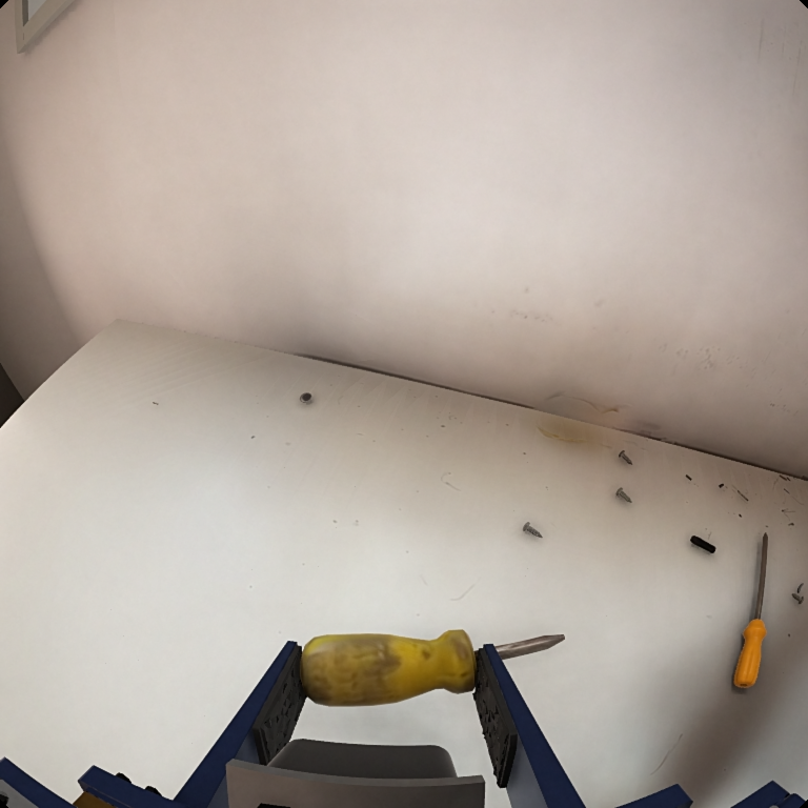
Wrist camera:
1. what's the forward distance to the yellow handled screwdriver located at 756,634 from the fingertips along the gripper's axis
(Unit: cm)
Projected onto the approach axis, the distance from the fingertips to the yellow handled screwdriver located at 756,634 comes to 3.1 cm.
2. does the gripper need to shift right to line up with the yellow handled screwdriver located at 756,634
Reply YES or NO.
YES
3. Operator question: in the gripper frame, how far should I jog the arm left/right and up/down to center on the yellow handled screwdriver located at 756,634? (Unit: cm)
To center the yellow handled screwdriver located at 756,634 on the tool axis, the gripper moves 23.9 cm right and 4.8 cm down.
